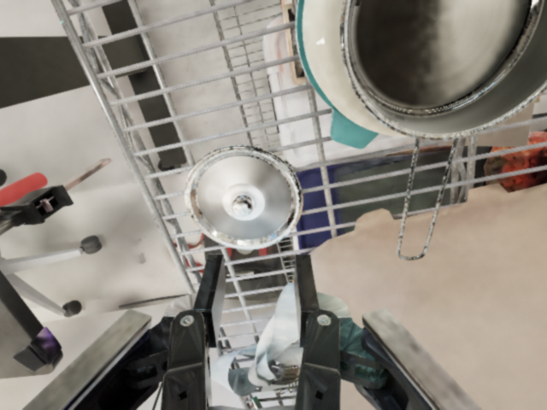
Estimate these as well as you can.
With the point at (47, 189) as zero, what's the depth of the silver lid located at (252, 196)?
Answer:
-59 millimeters
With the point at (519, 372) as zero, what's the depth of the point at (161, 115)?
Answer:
672 millimeters
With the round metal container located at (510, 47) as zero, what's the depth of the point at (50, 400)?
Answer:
-68 millimeters
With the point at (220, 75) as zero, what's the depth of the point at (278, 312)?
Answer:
67 millimeters
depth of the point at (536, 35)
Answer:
145 millimeters
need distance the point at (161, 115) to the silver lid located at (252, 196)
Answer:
716 millimeters
